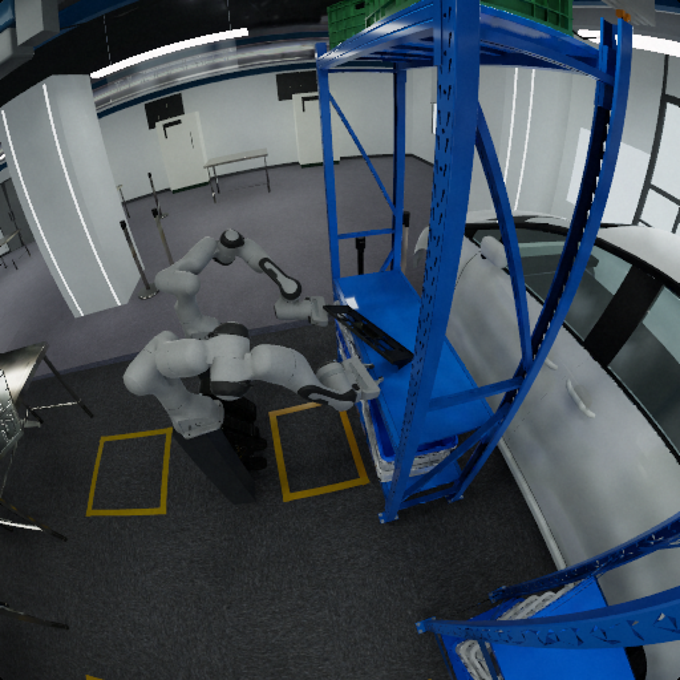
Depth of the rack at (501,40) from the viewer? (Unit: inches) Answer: 11.7 inches
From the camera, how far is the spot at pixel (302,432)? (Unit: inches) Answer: 80.9 inches
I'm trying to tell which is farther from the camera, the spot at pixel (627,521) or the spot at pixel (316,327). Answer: the spot at pixel (316,327)
